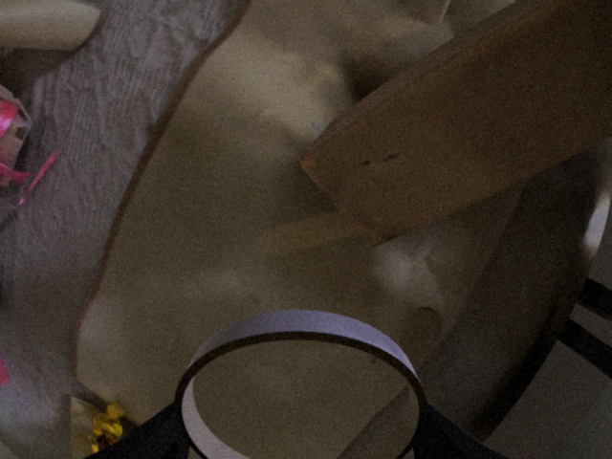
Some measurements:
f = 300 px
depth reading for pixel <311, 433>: 9.6in
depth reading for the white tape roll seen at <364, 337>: 2.9in
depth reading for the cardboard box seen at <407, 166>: 5.0in
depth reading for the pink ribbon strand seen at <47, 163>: 8.1in
